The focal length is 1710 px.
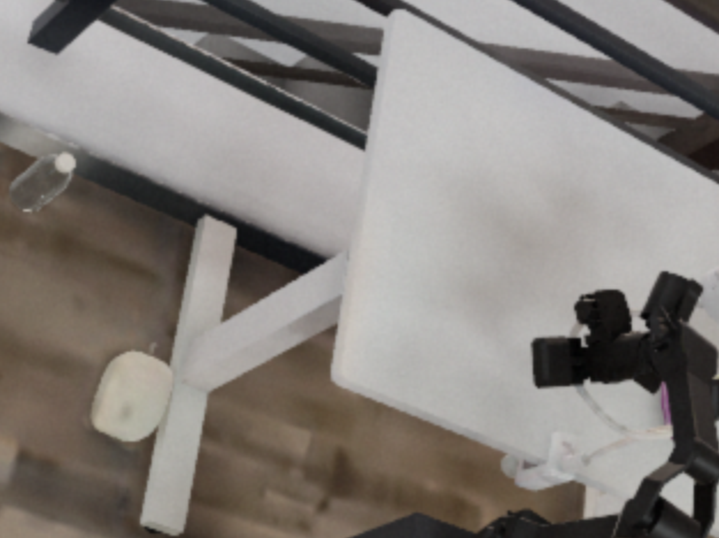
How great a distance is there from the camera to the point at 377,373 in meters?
2.26

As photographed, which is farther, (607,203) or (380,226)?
(607,203)

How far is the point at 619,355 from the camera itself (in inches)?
80.25

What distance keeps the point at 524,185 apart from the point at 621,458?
0.43 m

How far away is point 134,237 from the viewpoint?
3.06m

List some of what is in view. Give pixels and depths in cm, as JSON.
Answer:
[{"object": "small translucent container", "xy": [31, 194], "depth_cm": 289.7}]

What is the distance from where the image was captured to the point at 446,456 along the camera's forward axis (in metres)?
3.31

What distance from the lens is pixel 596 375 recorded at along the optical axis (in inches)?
82.38

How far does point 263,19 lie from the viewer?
110.88 inches

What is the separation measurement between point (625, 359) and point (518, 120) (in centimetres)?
64.8

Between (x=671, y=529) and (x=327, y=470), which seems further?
(x=327, y=470)

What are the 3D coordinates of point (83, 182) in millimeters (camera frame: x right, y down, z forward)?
(-478, -150, 3042)

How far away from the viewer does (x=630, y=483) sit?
2.46 metres

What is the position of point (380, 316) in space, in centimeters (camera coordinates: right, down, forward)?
(2.8, 6.3, 229.5)

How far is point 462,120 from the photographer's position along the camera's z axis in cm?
250.9

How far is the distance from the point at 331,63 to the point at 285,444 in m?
0.70

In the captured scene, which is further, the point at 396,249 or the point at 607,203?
the point at 607,203

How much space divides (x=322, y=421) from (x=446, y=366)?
864 millimetres
